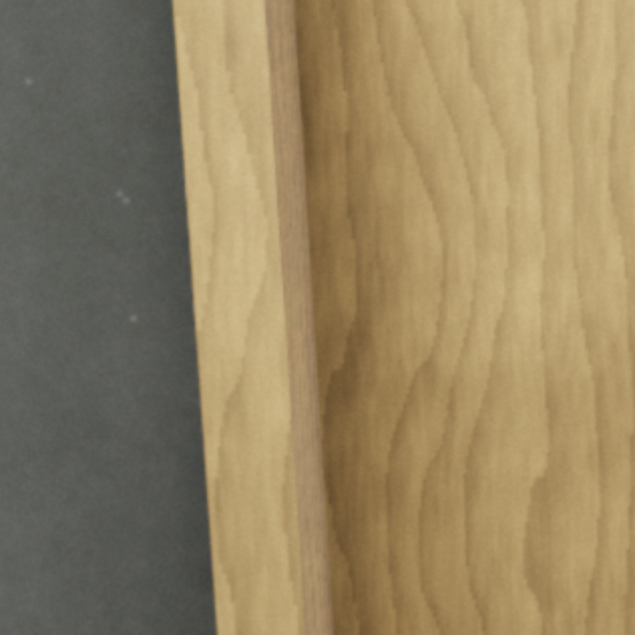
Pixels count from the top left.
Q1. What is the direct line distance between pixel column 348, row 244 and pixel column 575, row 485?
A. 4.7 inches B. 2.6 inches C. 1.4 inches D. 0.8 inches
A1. C

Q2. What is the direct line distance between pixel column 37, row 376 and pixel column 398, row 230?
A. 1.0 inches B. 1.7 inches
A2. B

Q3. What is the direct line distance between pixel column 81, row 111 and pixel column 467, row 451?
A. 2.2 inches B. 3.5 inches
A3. A

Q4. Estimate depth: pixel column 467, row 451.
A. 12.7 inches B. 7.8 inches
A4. B

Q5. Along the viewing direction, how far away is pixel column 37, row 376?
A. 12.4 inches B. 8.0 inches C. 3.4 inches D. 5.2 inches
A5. B

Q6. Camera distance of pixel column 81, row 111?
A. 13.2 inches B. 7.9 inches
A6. B

